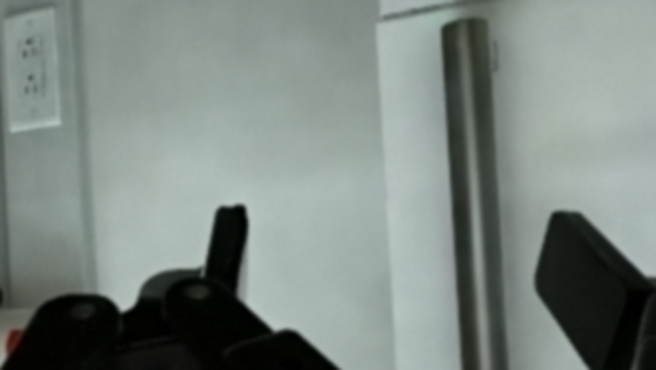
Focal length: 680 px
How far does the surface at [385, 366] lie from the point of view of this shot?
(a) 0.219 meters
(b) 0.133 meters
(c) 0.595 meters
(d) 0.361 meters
c

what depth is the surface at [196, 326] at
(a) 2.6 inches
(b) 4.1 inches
b

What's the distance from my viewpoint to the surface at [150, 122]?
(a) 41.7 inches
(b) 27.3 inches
b

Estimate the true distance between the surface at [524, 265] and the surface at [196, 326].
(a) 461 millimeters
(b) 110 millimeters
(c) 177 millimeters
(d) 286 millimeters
c

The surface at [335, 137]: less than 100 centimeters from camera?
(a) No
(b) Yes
b

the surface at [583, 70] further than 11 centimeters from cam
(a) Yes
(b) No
a

